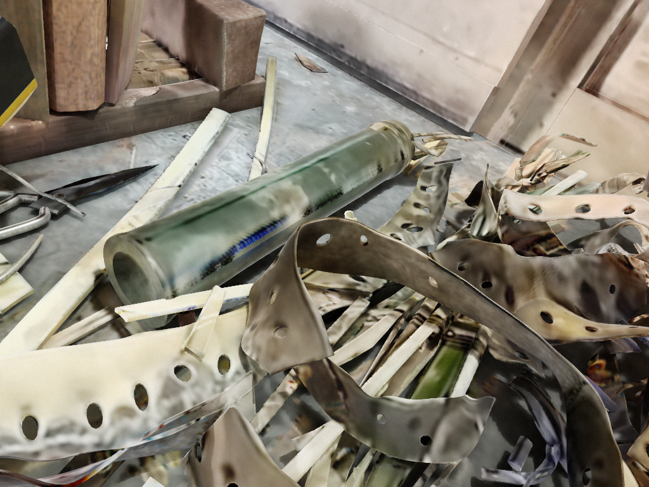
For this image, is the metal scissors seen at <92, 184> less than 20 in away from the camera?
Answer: Yes
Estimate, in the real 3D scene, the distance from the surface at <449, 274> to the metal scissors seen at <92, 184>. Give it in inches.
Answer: Approx. 11.0 in
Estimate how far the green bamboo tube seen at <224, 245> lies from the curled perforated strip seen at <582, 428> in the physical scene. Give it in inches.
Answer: Approx. 9.5 in
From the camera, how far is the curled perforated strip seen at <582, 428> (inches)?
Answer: Approx. 11.3 in
